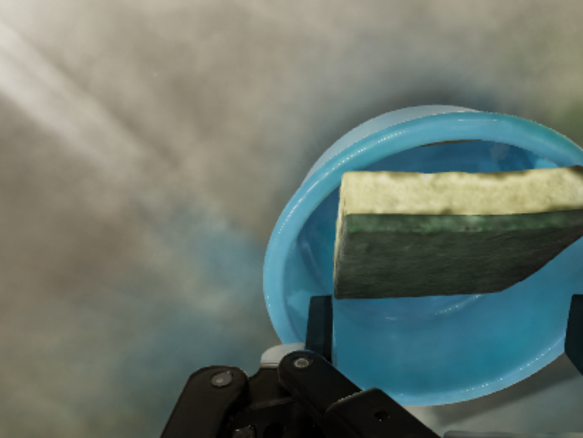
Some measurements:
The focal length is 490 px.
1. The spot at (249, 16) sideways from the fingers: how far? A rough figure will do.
7 centimeters left
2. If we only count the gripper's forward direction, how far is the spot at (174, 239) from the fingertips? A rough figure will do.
about 2 centimeters
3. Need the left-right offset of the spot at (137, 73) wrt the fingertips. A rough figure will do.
11 centimeters left
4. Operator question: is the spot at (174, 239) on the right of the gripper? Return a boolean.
false
